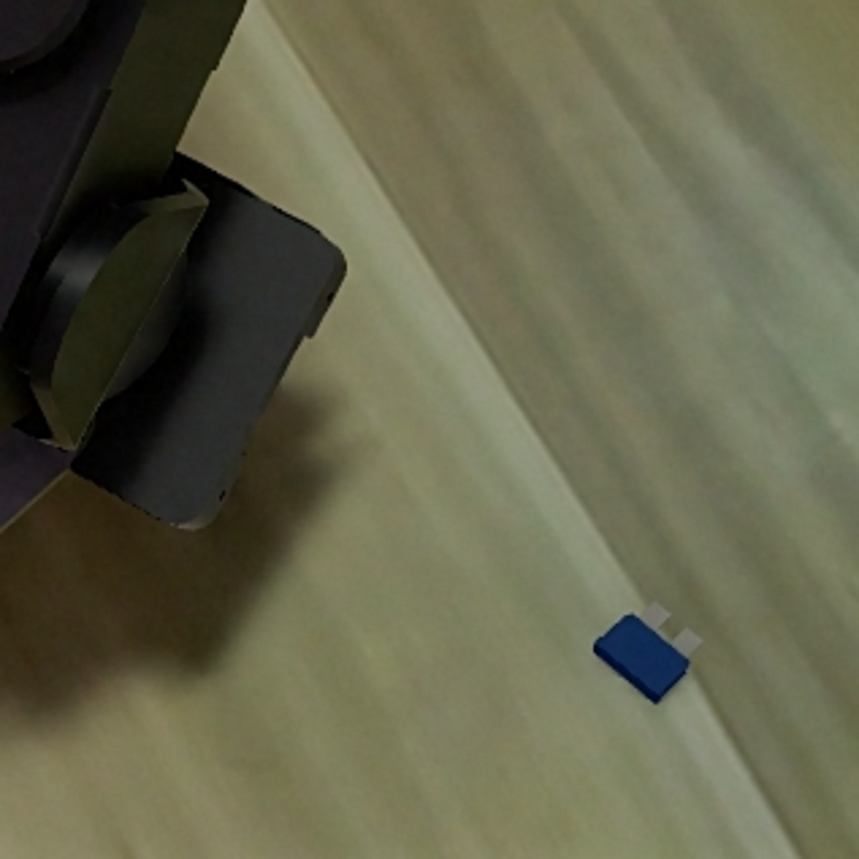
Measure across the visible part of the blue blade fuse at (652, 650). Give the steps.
Actual size ≈ 1.8 cm
Endpoints: (617, 621), (682, 674)
Apparent size = sqrt((682 - 617)^2 + (674 - 621)^2) = 84 px
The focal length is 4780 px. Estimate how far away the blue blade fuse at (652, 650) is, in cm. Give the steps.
Depth = focal length * actual size / apparent size = 4780 * 1.8 / 84 = 102.4 cm
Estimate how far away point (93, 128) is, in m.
0.845
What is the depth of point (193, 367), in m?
0.953
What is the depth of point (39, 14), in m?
0.832
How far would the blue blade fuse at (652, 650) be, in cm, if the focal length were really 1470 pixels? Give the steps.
Depth = focal length * actual size / apparent size = 1470 * 1.8 / 84 = 31.5 cm
